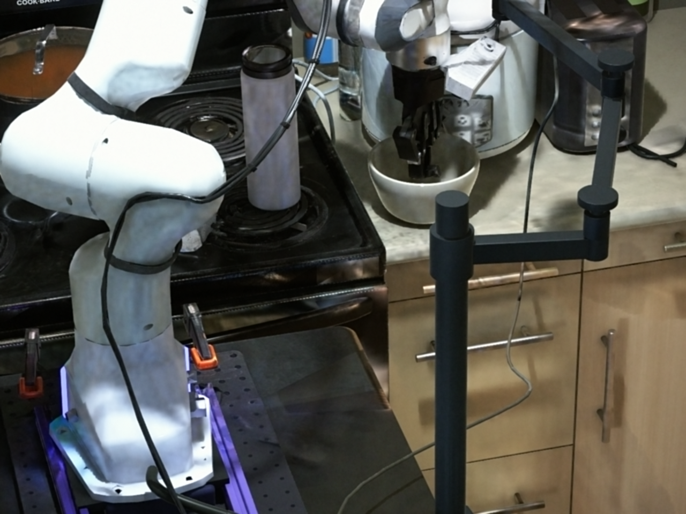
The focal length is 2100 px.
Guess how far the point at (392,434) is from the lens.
Approximately 8 feet.
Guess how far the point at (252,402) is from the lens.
Approximately 8 feet.
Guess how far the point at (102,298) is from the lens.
Approximately 7 feet.
